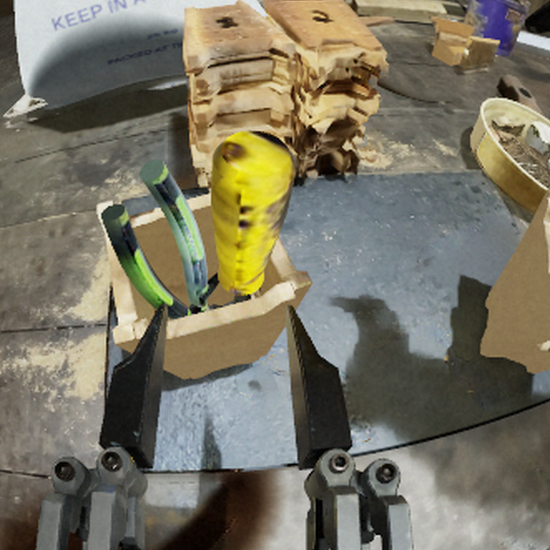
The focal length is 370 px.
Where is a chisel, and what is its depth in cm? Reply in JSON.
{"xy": [261, 203], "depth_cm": 15.0}
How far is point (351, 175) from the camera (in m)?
0.446
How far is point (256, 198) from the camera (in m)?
0.148
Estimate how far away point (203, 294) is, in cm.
29.6
